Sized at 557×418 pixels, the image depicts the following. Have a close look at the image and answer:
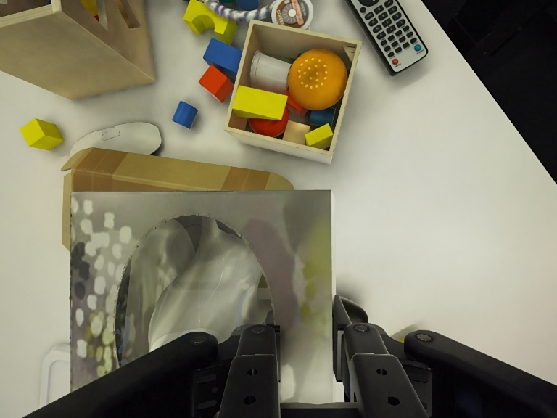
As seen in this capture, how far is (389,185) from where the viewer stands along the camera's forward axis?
34.5 cm

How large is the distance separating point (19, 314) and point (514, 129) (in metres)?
0.762

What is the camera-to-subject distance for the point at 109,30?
318 mm

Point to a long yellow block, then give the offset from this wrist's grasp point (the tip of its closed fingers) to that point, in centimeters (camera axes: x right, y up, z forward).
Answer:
[274, 104], offset (-1.7, 17.5, 17.1)

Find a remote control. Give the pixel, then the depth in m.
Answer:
[394, 52], 0.321 m

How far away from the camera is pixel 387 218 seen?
1.135 ft

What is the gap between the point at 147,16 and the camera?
40.0 cm

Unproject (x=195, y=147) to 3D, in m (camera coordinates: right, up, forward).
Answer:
(-0.116, 0.088, 0.390)

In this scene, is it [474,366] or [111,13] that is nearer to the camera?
[474,366]

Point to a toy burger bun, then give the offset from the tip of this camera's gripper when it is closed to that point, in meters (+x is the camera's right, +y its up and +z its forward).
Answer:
(316,85), offset (0.032, 0.198, 0.172)

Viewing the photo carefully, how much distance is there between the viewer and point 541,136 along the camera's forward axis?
95.0cm

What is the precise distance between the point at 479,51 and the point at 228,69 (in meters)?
0.987

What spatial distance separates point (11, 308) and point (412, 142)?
25.57 inches

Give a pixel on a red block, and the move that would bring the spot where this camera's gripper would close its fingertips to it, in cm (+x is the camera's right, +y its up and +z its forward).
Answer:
(209,79), offset (-10.3, 22.4, 21.9)

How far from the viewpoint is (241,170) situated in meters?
0.339

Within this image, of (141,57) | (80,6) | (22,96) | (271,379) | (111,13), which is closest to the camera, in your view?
(271,379)

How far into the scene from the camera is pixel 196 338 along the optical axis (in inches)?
3.42

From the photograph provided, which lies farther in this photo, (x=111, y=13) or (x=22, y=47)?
(x=111, y=13)

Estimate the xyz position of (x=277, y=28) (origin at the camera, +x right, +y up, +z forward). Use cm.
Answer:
(0.1, 20.8, 30.6)

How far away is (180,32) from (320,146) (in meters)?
0.268

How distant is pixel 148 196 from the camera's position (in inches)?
4.42
